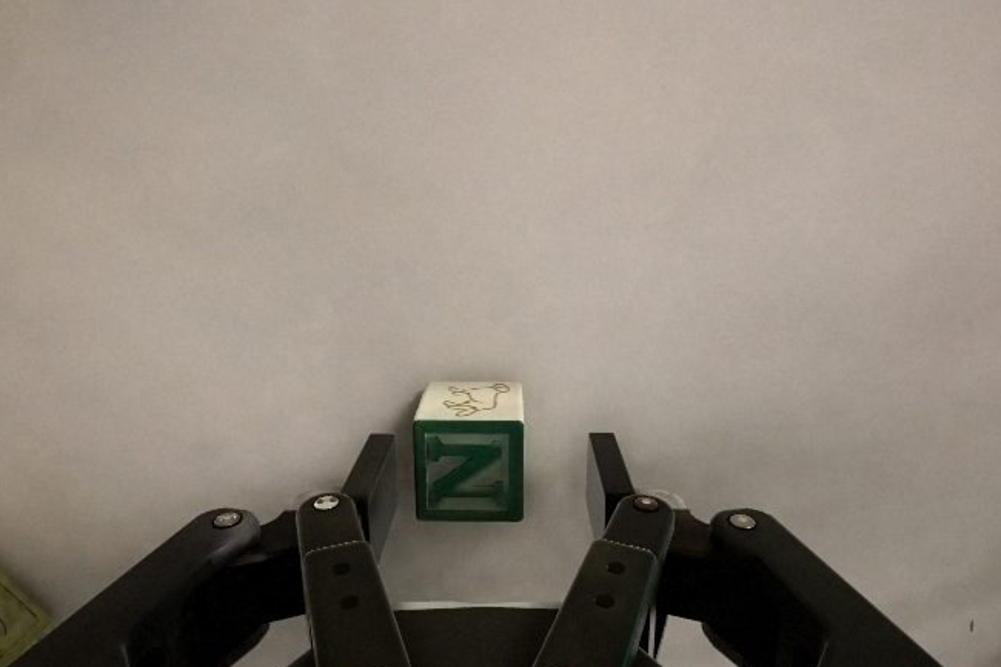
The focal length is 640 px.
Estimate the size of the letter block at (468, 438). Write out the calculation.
Real span ≈ 4.1 cm
Edge pixels: (468, 382), (468, 521)
Span in the image = 521 − 382 = 139 px
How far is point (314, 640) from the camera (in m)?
0.094
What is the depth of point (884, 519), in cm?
20.9
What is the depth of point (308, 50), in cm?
17.6
